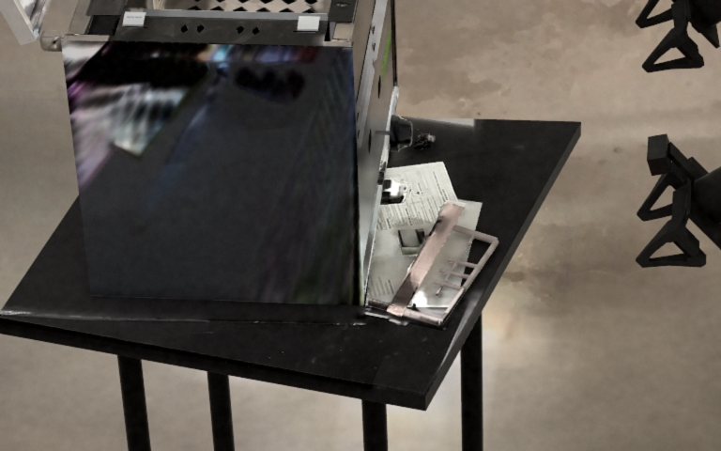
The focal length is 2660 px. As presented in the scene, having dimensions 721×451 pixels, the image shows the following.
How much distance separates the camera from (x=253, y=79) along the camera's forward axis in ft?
10.36

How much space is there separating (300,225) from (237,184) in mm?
96

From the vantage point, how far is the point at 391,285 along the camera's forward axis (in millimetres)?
3370

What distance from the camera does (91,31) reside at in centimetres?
324.3

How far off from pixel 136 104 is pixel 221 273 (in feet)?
0.87

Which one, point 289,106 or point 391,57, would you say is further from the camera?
point 391,57

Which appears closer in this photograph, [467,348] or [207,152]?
[207,152]

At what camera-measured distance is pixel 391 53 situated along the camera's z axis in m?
3.67

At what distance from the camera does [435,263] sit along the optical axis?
340.3 centimetres

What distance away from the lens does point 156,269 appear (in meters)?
3.34

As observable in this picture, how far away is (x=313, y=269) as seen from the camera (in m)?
3.31

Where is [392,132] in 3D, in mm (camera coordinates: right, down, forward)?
(42, -122, 3461)

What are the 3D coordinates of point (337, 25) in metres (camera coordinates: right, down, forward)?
(-0.027, -0.237, 3.158)

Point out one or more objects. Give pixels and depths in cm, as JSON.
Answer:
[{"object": "large metal box", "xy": [276, 172], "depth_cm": 323.4}, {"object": "small grey block", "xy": [408, 241], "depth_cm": 342.4}]

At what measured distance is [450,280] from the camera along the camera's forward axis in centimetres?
337.4

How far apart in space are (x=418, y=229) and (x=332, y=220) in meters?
0.21

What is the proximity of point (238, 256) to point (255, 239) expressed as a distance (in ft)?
0.12

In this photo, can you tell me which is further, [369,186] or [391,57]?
[391,57]
